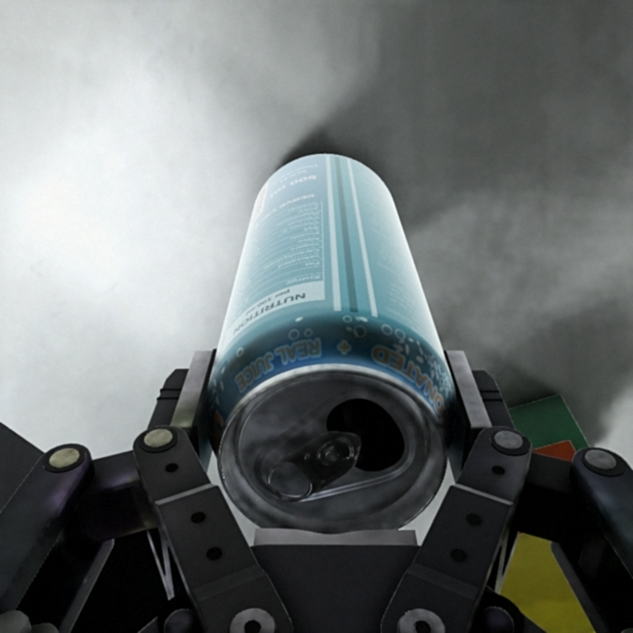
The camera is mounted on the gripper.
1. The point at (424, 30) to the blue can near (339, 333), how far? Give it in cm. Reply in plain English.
Roughly 17.6 centimeters in a straight line.
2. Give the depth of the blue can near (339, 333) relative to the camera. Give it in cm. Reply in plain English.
Its depth is about 14.6 centimeters.
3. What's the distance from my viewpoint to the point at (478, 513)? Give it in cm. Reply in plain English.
11.8 centimeters or so.
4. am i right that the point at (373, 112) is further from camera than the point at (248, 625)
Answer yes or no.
yes
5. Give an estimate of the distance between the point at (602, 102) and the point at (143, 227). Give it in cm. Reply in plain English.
About 21.6 centimeters, straight-line.
